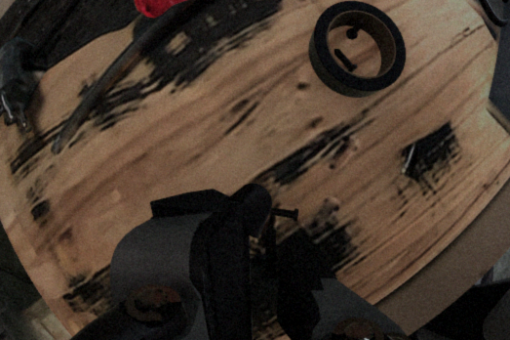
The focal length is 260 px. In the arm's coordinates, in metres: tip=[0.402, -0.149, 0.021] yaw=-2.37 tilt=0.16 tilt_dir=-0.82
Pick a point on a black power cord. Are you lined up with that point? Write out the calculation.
Black power cord: pixel (8, 78)
Spot straight below the gripper: (269, 225)
Error right in the image ≈ -0.167 m
Error up in the image ≈ 0.083 m
Image right, in the arm's axes = (cos(yaw), sin(yaw)) = (cos(-2.37), sin(-2.37)) = (-0.717, -0.697)
Image up, in the arm's axes = (-sin(yaw), cos(yaw)) = (0.697, -0.717)
Move = error right * image right + error up * image up = -0.167 * (-0.717, -0.697) + 0.083 * (0.697, -0.717) = (0.178, 0.057) m
Target = tip + move = (0.402, -0.149) + (0.178, 0.057) = (0.580, -0.092) m
Distance to move = sqrt(0.178^2 + 0.057^2) = 0.187 m
Lined up (within 0.02 m)? 0.187 >= 0.02, so no
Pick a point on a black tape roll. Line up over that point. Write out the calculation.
Black tape roll: pixel (359, 87)
Spot straight below the gripper: (269, 225)
Error right in the image ≈ 0.041 m
Error up in the image ≈ 0.066 m
Image right, in the arm's axes = (cos(yaw), sin(yaw)) = (cos(-2.37), sin(-2.37)) = (-0.717, -0.697)
Image up, in the arm's axes = (-sin(yaw), cos(yaw)) = (0.697, -0.717)
Move = error right * image right + error up * image up = 0.041 * (-0.717, -0.697) + 0.066 * (0.697, -0.717) = (0.017, -0.076) m
Target = tip + move = (0.402, -0.149) + (0.017, -0.076) = (0.419, -0.225) m
Distance to move = sqrt(0.017^2 + (-0.076)^2) = 0.078 m
Already lined up (within 0.02 m)? 0.078 >= 0.02, so no
